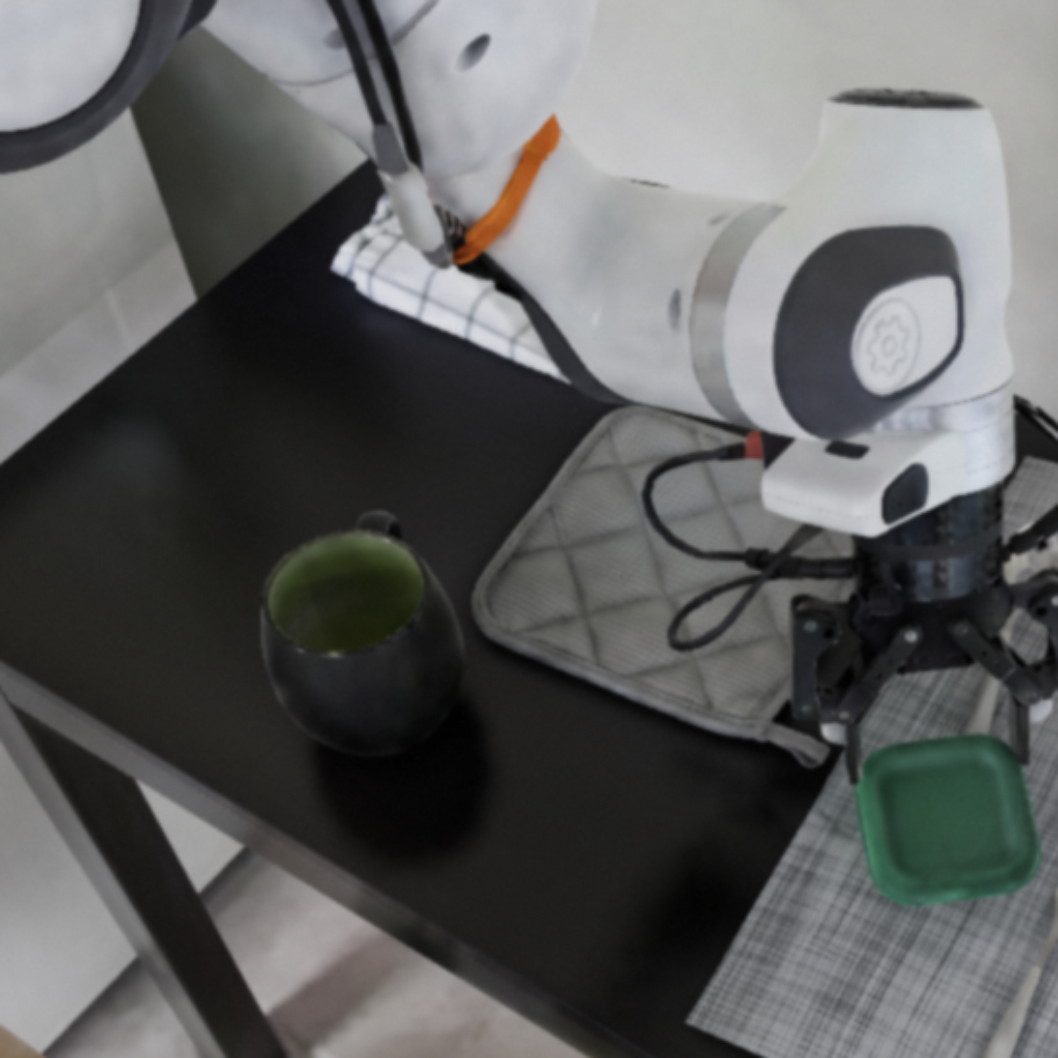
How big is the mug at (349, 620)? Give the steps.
Real size: about 12.4 cm
Edge pixels: (309, 540), (412, 746)
Apparent size = sqrt((412 - 309)^2 + (746 - 540)^2) = 230 px
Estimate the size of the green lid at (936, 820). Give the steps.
Real size: about 9.0 cm
Edge pixels: (862, 833), (1032, 805)
Apparent size = sqrt((1032 - 862)^2 + (833 - 805)^2) = 172 px
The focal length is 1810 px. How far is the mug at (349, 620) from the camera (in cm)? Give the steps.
Depth = focal length * real size / apparent size = 1810 * 12.4 / 230 = 97.6 cm
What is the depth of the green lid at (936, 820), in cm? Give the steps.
Depth = focal length * real size / apparent size = 1810 * 9.0 / 172 = 94.7 cm
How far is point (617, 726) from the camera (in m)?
1.040
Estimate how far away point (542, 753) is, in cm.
102.9
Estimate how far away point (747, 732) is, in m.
1.024
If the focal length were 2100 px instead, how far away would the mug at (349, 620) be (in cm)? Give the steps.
Depth = focal length * real size / apparent size = 2100 * 12.4 / 230 = 113.2 cm
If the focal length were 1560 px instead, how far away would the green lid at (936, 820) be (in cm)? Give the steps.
Depth = focal length * real size / apparent size = 1560 * 9.0 / 172 = 81.6 cm
